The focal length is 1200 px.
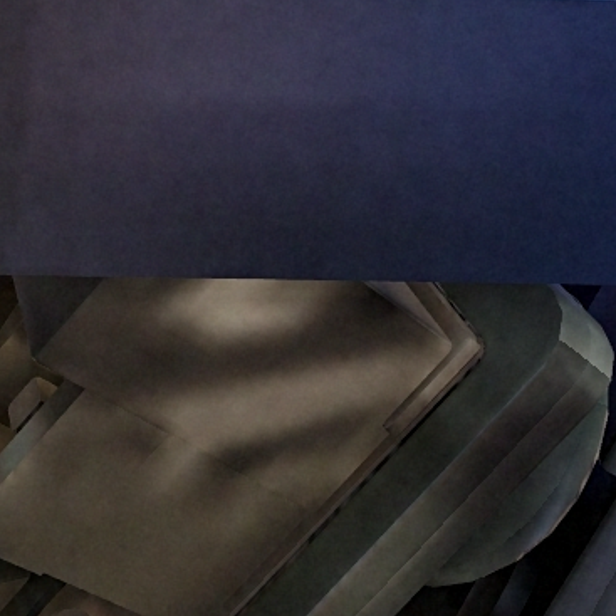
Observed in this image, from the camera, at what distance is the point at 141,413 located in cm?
5.6

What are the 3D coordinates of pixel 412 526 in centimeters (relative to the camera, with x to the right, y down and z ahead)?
(0.5, 1.0, 5.9)

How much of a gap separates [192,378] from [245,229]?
0.031 metres

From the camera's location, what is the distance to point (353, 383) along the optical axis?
6.0 cm

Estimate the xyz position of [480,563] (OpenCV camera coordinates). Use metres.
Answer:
(0.009, 0.013, 0.065)

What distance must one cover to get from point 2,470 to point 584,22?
0.133 feet

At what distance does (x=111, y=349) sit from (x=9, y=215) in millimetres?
29

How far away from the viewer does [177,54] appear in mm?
24

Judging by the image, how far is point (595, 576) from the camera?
0.073 metres

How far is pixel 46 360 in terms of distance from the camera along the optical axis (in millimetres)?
53

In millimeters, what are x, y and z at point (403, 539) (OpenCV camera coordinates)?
(5, 11, 60)

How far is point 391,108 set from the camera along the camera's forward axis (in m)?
0.025

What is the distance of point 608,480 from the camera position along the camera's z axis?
74 millimetres

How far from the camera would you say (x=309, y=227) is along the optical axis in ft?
0.086

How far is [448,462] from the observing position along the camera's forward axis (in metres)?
0.058
